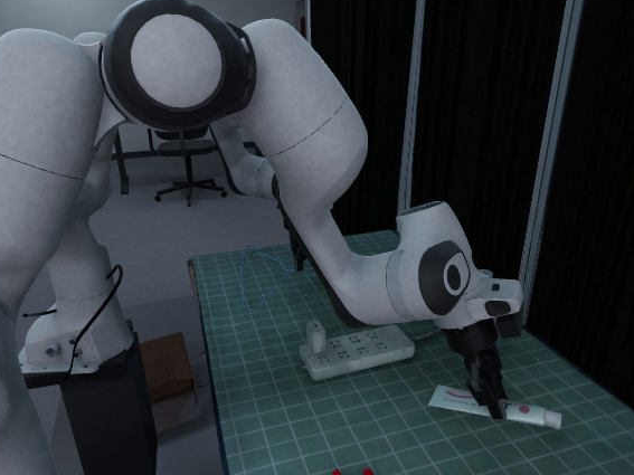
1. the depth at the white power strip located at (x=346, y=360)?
92.9 centimeters
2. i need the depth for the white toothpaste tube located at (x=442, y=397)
77.3 centimeters
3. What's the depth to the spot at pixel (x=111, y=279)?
95.0 centimeters
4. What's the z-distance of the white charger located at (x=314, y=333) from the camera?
93.3 centimeters
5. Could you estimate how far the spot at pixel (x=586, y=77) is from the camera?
105.9 centimeters
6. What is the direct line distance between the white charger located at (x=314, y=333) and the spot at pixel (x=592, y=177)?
71.1 centimeters
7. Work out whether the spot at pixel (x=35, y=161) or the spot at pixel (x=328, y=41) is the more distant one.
the spot at pixel (x=328, y=41)
